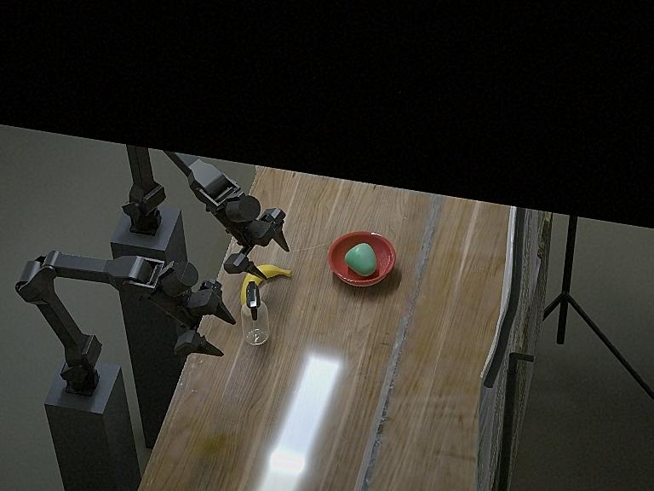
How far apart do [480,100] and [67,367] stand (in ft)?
6.142

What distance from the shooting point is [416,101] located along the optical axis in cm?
267.4

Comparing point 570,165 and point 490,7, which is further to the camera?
point 490,7

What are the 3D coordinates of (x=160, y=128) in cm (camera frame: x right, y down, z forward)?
(-23.3, -16.4, 267.0)

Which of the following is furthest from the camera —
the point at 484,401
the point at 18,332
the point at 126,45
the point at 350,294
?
the point at 18,332

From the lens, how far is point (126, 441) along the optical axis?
4.552 m

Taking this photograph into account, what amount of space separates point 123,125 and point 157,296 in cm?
135.4

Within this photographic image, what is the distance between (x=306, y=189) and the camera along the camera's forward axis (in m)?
4.749

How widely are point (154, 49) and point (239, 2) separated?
0.513 feet

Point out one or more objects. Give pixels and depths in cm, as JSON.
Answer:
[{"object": "spray bottle", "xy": [254, 328], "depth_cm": 437.0}, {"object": "green apple", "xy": [363, 263], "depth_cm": 450.7}]

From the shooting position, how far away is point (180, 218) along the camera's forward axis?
4.735 meters

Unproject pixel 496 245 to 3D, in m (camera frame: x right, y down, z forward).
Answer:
(0.409, -0.001, 4.609)

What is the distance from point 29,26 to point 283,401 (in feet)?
5.557

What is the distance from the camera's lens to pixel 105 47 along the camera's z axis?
9.080 ft

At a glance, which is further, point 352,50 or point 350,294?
point 350,294

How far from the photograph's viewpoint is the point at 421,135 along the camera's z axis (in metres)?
2.630

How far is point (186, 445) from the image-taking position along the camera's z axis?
4246 millimetres

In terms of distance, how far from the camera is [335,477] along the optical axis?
4177 mm
